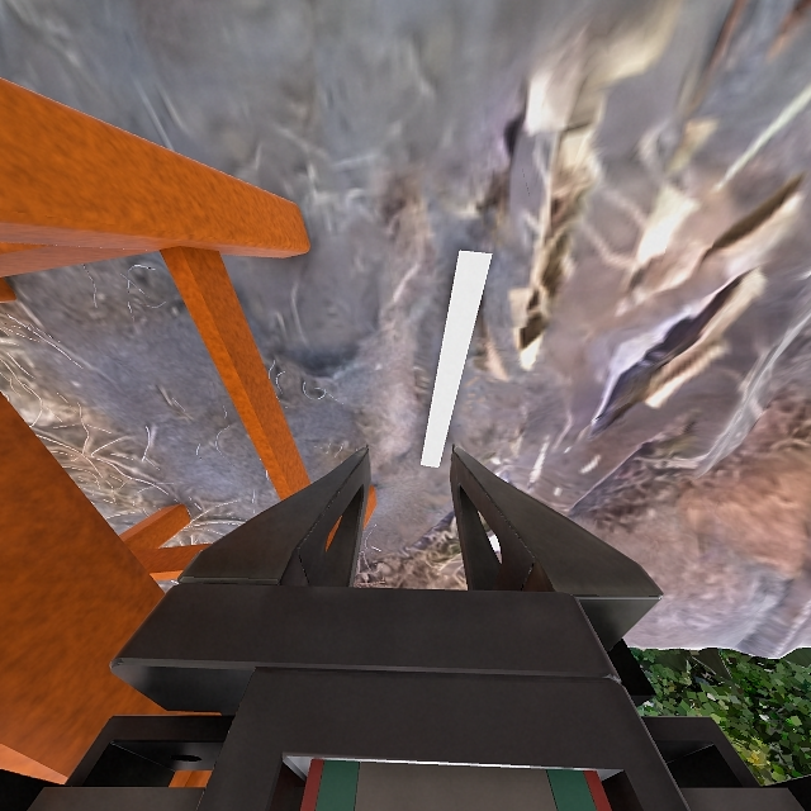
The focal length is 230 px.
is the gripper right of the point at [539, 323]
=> no
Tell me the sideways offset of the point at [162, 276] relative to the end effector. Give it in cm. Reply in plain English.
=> Measured sideways from the fingers, the position of the point at [162, 276] is 21.1 cm to the left.
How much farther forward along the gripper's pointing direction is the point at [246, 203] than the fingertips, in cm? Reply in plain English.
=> Looking down the gripper's axis, the fingertips are behind the point at [246, 203] by 6.9 cm.
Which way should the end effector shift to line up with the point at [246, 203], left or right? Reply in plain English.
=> With the gripper as reference, the point at [246, 203] sits to the left.
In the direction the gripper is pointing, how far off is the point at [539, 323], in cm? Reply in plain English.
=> Only counting the approach direction, the point at [539, 323] is forward of the fingertip plane by 10.3 cm.
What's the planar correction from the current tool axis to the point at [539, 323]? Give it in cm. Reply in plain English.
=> Aligning the claw with the point at [539, 323] in the end effector's frame takes 10.4 cm to the right and 5.0 cm up.
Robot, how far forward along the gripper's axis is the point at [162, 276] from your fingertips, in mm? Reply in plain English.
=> Measured along the approach axis, the fingertips are short of the point at [162, 276] by 138 mm.
